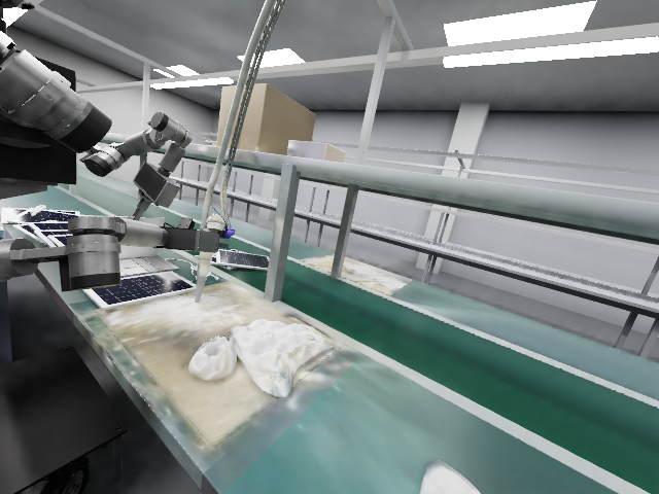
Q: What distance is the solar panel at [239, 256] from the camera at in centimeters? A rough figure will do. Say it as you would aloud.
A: One hundred six centimetres.
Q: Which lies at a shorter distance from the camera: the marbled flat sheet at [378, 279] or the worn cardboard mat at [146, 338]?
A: The worn cardboard mat.
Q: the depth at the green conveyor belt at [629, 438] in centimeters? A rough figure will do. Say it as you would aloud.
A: Fifty-one centimetres.
